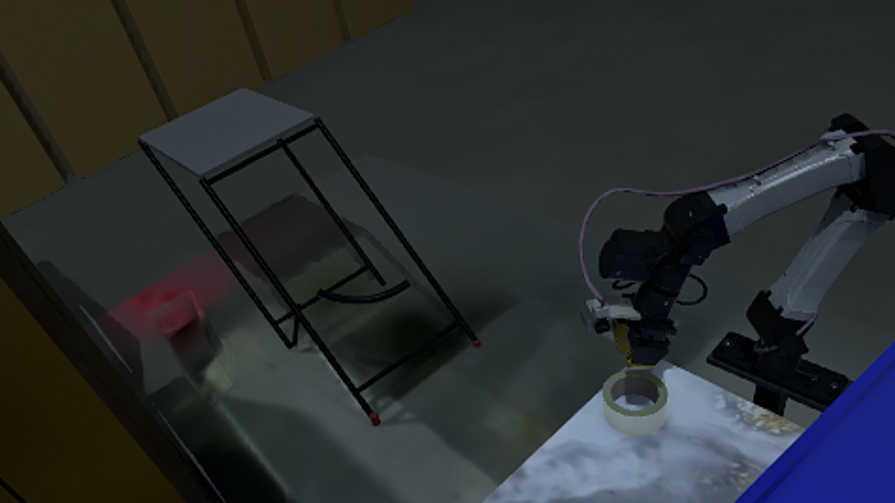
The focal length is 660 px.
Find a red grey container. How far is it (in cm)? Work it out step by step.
Position in the image: (193, 353)
Edge pixels: (168, 301), (226, 393)
Size in the image = √((226 − 168)² + (393 − 301)²) = 109 px
True size ≈ 39.7 cm
Distance = focal length × true size / size in the image = 660 × 39.7 / 109 = 240.4 cm
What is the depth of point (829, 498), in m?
0.548
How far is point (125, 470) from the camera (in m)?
1.058
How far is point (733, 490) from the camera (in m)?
0.987
